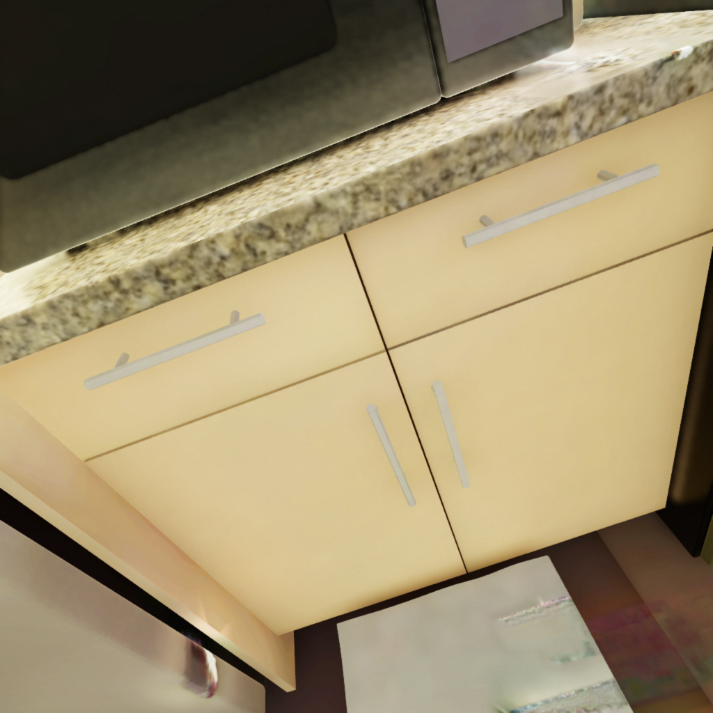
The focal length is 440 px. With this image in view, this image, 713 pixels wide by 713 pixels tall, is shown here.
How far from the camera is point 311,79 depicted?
40.0 centimetres

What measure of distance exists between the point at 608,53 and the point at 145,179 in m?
0.44

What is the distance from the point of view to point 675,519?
2.658 feet

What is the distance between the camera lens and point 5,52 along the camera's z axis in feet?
1.18

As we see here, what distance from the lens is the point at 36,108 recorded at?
38.2 centimetres

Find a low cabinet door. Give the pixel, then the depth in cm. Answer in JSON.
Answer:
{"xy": [345, 482], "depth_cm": 62.3}

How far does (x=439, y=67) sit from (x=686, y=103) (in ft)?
0.73

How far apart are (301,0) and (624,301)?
452 millimetres

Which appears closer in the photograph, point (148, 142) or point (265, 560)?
point (148, 142)

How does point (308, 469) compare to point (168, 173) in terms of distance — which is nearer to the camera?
point (168, 173)

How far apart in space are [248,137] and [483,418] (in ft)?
1.43

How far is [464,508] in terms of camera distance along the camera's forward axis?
70.6 cm

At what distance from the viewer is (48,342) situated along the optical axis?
39.3 cm

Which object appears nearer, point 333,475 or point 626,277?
point 626,277

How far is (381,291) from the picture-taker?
1.502 ft

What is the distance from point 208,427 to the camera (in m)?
0.53

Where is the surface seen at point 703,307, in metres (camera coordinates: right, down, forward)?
(0.433, -0.061, 0.552)

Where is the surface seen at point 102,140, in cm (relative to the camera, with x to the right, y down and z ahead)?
(-23.1, -19.6, 40.2)
